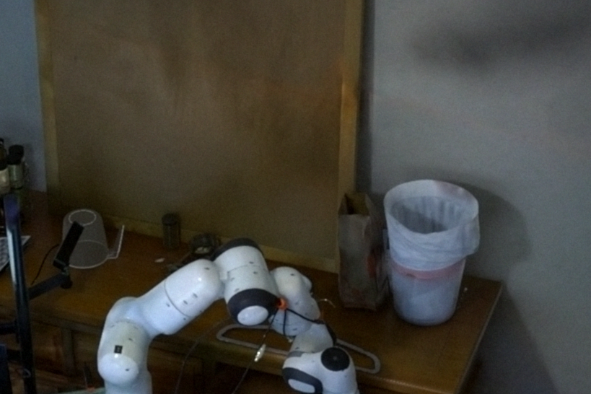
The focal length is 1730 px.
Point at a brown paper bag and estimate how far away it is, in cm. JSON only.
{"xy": [369, 232], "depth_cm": 441.9}
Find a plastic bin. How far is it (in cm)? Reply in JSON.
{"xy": [428, 286], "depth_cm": 440.1}
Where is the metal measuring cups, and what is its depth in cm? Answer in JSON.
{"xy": [211, 242], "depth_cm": 476.8}
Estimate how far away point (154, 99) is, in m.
4.59
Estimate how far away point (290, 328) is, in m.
4.00
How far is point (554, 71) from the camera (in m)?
4.23
